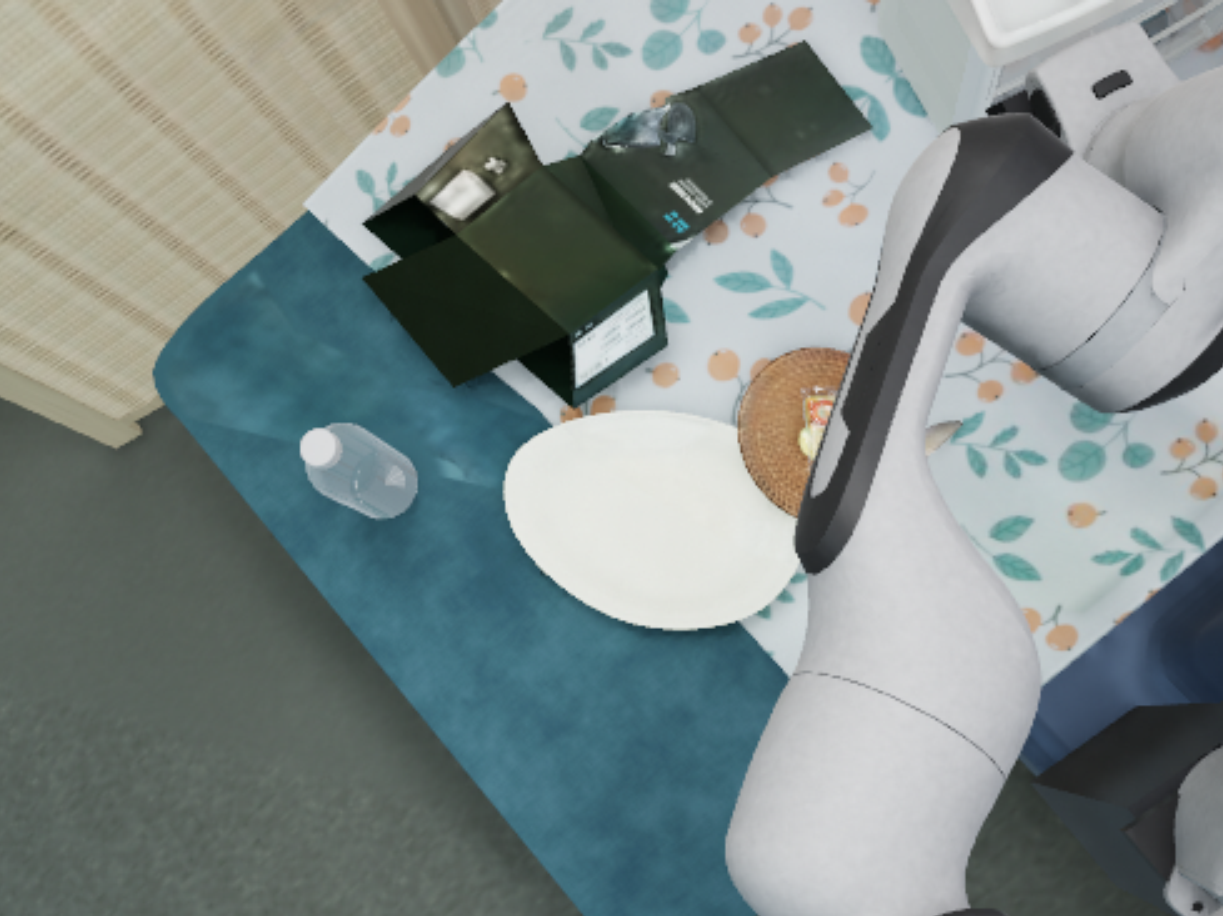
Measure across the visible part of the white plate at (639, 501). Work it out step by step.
True size ~ 18.5 cm
Edge pixels: (652, 410), (652, 628)
Apparent size = 628 - 410 = 218 px
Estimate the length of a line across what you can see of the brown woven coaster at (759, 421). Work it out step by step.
True size ~ 12.7 cm
Edge pixels: (759, 487), (805, 348)
Apparent size = sqrt((805 - 759)**2 + (487 - 348)**2) = 146 px
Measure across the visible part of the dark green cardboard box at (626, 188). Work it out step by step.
True size ~ 41.7 cm
Edge pixels: (428, 356), (803, 40)
Apparent size = sqrt((803 - 428)**2 + (356 - 40)**2) = 490 px
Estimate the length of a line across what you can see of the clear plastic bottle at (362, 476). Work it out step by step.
True size ~ 6.1 cm
Edge pixels: (346, 505), (382, 441)
Apparent size = sqrt((382 - 346)**2 + (505 - 441)**2) = 73 px
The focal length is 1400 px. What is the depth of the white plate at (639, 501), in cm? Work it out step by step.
Depth = focal length * true size / apparent size = 1400 * 18.5 / 218 = 118.8 cm
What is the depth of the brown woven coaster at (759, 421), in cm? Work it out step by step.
Depth = focal length * true size / apparent size = 1400 * 12.7 / 146 = 121.8 cm
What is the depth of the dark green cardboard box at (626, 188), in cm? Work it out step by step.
Depth = focal length * true size / apparent size = 1400 * 41.7 / 490 = 119.1 cm
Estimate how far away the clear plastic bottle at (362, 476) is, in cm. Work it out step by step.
Depth = focal length * true size / apparent size = 1400 * 6.1 / 73 = 117.0 cm
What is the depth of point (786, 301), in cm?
118.5
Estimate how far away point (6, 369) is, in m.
1.776
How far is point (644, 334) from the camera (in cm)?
116.3
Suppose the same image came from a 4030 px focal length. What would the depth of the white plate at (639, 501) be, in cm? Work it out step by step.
Depth = focal length * true size / apparent size = 4030 * 18.5 / 218 = 342.0 cm
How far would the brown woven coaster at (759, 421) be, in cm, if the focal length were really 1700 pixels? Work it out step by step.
Depth = focal length * true size / apparent size = 1700 * 12.7 / 146 = 147.9 cm
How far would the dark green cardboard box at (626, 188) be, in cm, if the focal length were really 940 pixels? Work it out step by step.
Depth = focal length * true size / apparent size = 940 * 41.7 / 490 = 80.0 cm
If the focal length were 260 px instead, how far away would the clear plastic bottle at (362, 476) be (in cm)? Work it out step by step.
Depth = focal length * true size / apparent size = 260 * 6.1 / 73 = 21.7 cm
